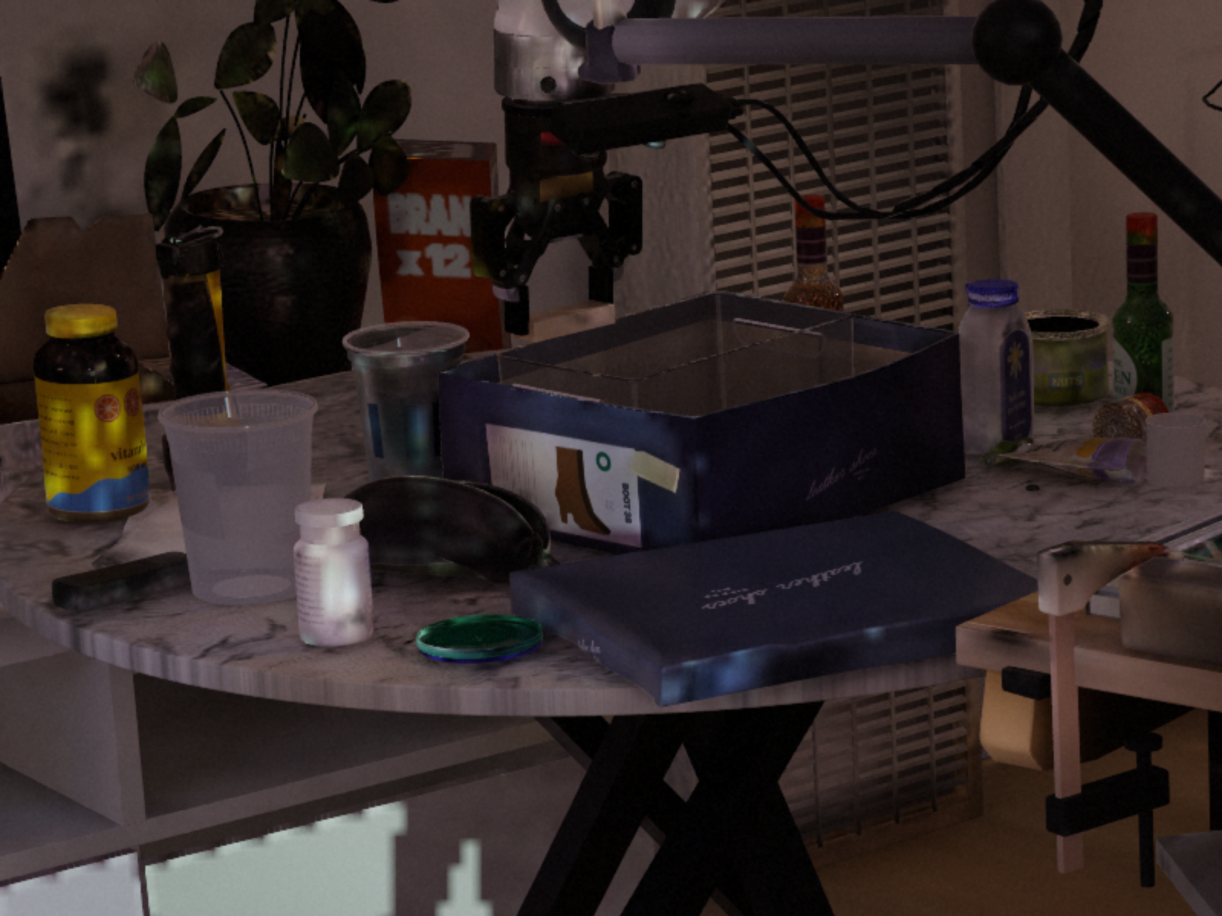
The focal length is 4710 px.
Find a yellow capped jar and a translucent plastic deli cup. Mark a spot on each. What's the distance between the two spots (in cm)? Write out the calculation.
Yellow capped jar: at (109, 399), depth ≈ 364.2 cm
Translucent plastic deli cup: at (250, 456), depth ≈ 338.6 cm
Offset in the image plane ≈ 14.7 cm
Depth offset = 364.2 - 338.6 = 25.6 cm
Straight-line distance = √(offset in the image plane² + depth offset²) = √(14.7² + 25.6²) = 29.5 cm
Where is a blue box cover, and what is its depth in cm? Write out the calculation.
Location: (805, 575)
Edge pixels: (570, 641), (1018, 570)
Span in the image = √((1018 - 570)² + (641 - 570)²) = 454 px
Real span ≈ 32.1 cm
Depth = focal length × real span / span in the image = 4710 × 32.1 / 454 = 333.0 cm
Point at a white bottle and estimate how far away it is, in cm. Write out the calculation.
Location: (332, 568)
Edge pixels: (329, 527), (338, 646)
Span in the image = √((338 - 329)² + (646 - 527)²) = 119 px
Real span ≈ 8.5 cm
Depth = focal length × real span / span in the image = 4710 × 8.5 / 119 = 336.4 cm
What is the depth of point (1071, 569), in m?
3.049
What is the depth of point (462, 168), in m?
4.208
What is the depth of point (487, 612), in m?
3.385
